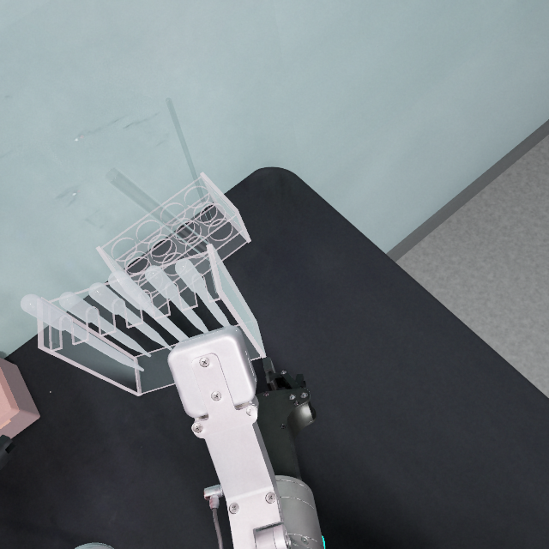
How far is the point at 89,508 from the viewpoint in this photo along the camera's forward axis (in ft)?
1.641

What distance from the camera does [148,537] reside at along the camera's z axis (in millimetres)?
479

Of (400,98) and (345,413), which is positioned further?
(400,98)

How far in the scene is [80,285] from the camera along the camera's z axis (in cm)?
59.1

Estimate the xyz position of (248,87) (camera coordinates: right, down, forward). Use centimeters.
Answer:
(-3.0, -21.4, 54.0)

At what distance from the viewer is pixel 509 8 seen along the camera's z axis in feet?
2.601

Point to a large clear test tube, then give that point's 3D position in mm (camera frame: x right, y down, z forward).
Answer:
[174,222], at (-111, -57, 522)

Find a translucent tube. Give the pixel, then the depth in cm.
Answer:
(100, 289), 35.2 cm

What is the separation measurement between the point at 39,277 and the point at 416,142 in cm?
72.2

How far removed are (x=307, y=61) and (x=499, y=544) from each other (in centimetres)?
54.9

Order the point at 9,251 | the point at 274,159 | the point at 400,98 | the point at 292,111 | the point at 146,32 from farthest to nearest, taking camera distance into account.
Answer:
the point at 400,98, the point at 274,159, the point at 292,111, the point at 9,251, the point at 146,32

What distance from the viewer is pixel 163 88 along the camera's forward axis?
46.8 cm

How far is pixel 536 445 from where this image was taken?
1.502 feet

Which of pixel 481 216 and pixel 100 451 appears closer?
pixel 100 451

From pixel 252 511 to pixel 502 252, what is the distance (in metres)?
1.264

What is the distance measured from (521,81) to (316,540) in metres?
1.103

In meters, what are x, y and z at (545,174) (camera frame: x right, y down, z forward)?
(0.809, -0.299, 1.410)

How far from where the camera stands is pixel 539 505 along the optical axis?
437 millimetres

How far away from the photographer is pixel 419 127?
0.888m
